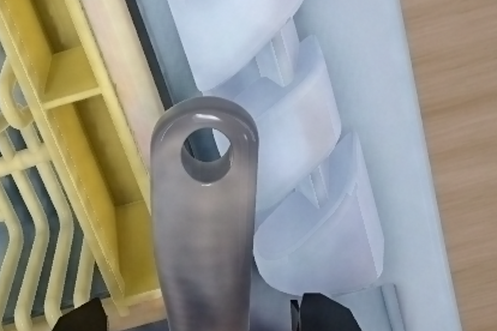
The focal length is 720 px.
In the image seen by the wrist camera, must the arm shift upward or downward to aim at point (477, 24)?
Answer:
up
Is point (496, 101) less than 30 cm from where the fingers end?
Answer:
yes
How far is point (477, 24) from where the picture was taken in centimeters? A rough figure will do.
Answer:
25 cm
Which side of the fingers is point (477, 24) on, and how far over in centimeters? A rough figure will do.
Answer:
right: 10 cm
